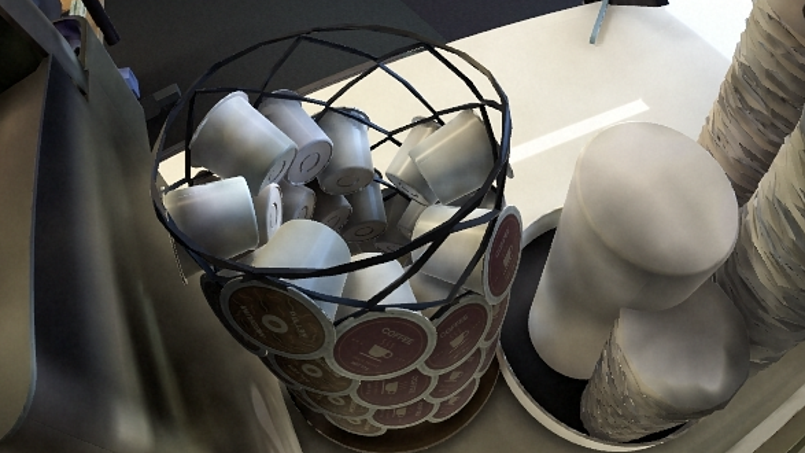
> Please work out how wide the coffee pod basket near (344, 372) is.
16.5 cm
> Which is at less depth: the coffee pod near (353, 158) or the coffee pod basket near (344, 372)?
the coffee pod basket
